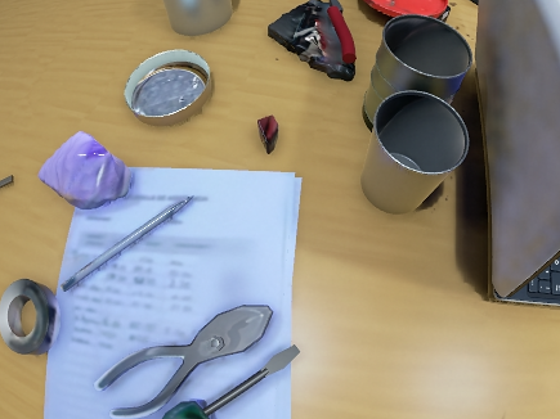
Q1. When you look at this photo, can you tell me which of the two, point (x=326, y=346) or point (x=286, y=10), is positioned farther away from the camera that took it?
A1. point (x=286, y=10)

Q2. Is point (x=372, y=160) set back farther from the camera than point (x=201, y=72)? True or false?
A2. False

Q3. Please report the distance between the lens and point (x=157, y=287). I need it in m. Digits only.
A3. 0.282

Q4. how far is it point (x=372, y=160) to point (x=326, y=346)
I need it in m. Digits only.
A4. 0.146

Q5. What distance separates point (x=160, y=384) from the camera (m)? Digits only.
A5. 0.253

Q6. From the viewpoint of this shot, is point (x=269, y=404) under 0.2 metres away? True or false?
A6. False

